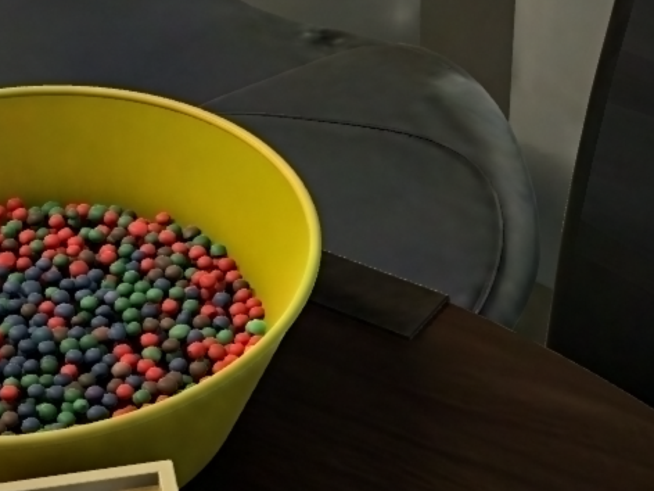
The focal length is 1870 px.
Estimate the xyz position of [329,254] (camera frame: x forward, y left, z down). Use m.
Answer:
(0.647, -0.001, 0.003)

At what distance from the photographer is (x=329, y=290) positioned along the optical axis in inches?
24.82

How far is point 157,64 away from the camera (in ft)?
6.427

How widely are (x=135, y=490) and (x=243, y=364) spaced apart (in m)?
0.047

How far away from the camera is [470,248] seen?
1.765 m

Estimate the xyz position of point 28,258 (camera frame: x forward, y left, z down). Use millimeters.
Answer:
(594, 95, 4)

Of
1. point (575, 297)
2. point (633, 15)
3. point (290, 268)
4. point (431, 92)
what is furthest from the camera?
point (431, 92)

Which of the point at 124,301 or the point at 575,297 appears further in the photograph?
the point at 575,297

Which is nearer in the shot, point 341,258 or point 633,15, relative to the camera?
point 341,258

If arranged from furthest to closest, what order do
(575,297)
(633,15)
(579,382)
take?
(575,297) > (633,15) > (579,382)

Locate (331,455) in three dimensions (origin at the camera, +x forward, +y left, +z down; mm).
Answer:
(567, -1, 64)

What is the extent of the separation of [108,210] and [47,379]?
0.274ft

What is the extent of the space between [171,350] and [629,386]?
1172 mm

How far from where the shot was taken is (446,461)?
565mm

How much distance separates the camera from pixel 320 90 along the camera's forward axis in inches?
76.25

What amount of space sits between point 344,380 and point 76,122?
122 millimetres

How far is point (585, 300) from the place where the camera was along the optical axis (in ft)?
5.503

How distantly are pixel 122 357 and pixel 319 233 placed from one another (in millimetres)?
69

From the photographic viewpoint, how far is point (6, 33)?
6.375 ft

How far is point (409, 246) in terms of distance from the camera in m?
1.759

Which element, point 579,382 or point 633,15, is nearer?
point 579,382

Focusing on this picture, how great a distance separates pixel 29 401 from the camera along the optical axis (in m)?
0.541

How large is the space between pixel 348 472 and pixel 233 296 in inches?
2.63
